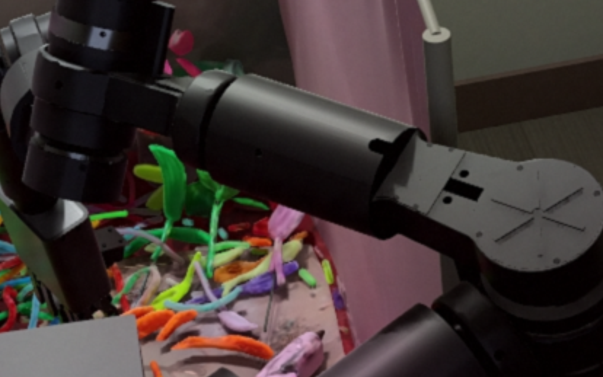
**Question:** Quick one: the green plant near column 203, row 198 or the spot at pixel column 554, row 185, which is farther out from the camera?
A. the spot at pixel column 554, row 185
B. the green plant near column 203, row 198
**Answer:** B

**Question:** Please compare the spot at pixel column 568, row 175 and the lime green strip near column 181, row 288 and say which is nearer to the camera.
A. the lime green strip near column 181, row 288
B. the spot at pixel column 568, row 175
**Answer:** B

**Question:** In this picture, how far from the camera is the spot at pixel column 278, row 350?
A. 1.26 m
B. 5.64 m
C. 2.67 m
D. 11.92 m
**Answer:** C

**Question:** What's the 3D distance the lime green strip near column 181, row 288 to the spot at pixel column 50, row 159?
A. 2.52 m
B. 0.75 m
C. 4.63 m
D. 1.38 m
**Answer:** B

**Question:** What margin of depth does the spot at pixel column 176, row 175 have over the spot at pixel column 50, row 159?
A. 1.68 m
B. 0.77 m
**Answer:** B

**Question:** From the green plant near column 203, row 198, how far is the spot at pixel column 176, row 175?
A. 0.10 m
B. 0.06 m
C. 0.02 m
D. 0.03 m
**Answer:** B

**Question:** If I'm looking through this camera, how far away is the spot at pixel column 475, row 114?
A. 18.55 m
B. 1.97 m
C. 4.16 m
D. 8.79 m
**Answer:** C

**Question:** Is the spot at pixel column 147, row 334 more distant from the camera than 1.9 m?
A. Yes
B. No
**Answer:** A

